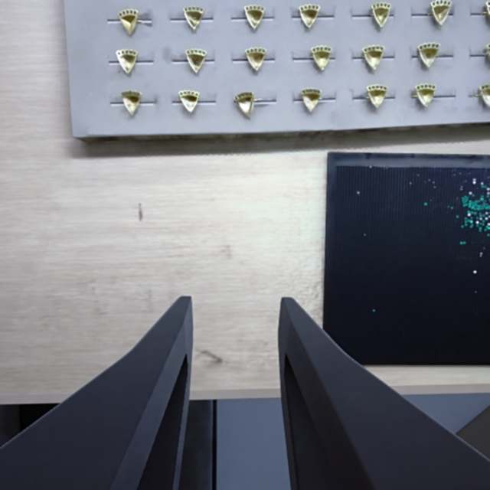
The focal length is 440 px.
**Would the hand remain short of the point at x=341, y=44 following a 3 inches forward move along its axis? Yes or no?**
yes

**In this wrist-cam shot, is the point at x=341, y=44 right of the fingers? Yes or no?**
yes

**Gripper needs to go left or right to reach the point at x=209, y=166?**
left

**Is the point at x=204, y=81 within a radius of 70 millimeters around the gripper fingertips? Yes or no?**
no

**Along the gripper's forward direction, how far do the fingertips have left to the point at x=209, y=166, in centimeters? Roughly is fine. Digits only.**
12

